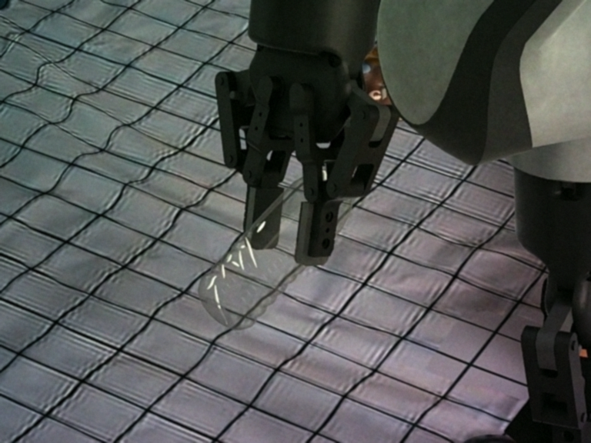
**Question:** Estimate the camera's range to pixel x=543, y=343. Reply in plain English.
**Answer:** Looks like 92.7 cm.

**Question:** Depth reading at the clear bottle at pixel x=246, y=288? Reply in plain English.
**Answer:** Maybe 112.5 cm.

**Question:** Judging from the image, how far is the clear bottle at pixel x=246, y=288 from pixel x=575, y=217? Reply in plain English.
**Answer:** Just about 25.9 cm.

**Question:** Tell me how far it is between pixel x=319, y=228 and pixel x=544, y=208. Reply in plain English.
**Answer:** 22.5 cm

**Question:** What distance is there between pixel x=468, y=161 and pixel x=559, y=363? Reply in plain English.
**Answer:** I'd say 16.2 cm.

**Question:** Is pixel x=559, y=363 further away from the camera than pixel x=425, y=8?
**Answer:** Yep.

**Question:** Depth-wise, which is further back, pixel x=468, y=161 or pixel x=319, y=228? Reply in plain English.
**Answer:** Pixel x=319, y=228, it's more distant.

